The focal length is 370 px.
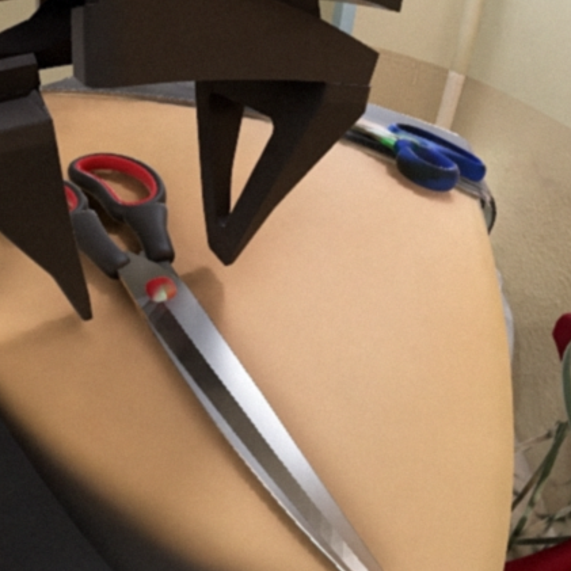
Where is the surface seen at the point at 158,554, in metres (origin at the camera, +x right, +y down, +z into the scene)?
(-0.027, 0.062, 0.065)

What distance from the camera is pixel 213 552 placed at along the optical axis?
0.226 ft

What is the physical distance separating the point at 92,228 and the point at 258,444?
0.106 m

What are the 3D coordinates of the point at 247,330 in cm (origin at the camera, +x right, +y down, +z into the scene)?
(-1.3, 1.5, 12.3)

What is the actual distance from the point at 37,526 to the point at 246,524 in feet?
0.165

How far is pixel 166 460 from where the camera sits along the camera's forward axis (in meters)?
0.084

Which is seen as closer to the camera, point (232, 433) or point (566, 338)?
point (232, 433)

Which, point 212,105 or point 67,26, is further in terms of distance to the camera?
point 212,105

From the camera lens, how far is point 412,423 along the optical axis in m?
0.107

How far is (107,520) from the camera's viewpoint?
2.68 inches

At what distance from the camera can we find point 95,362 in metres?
0.100

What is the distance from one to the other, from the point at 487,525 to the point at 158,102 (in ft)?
1.277

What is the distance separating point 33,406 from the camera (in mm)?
84

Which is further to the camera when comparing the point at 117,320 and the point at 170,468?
the point at 117,320

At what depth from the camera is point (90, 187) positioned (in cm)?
16.1

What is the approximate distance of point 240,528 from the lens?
0.075 metres

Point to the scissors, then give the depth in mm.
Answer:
[258, 450], 87 mm

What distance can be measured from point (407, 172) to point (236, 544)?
0.249 metres
